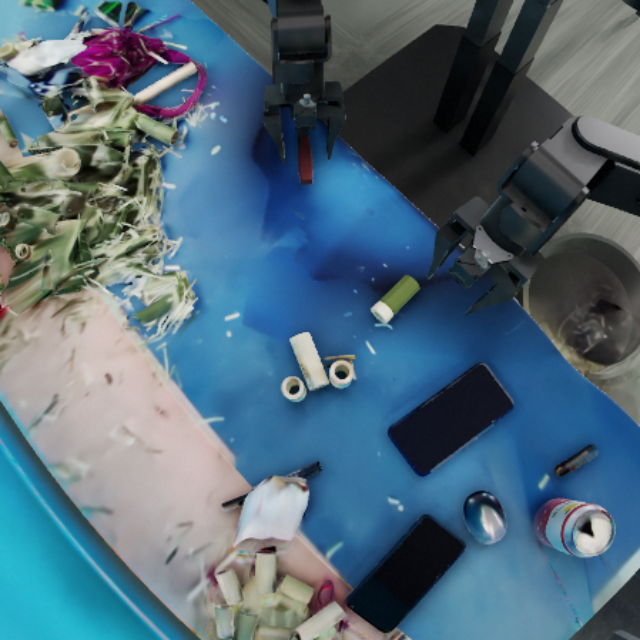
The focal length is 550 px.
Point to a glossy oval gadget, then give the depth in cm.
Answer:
[483,526], 62.2 cm

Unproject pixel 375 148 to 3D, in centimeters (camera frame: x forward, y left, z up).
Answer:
(133.7, -13.6, 43.0)

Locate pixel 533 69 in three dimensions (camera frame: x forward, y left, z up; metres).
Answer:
(1.673, -0.736, 0.868)

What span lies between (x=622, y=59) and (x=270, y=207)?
1743 millimetres

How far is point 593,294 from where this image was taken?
4.866 ft

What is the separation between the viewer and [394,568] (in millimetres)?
626

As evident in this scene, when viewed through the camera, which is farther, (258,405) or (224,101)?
(224,101)

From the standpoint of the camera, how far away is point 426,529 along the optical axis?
0.636 metres

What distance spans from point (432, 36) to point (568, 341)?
974 millimetres

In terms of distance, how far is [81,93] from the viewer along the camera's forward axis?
0.756 meters

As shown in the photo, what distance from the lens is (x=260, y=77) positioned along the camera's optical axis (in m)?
0.789

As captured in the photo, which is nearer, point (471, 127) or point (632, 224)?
point (471, 127)

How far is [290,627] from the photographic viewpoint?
0.610 meters

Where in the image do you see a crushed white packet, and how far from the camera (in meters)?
(275, 493), 0.637 meters

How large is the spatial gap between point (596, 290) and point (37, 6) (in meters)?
1.595

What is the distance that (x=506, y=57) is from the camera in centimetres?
97.0

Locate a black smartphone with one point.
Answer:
(422, 452)

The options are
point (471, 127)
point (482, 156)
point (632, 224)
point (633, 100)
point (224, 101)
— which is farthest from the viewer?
point (633, 100)

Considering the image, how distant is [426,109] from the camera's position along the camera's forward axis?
1.365 meters

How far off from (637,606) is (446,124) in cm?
148.9
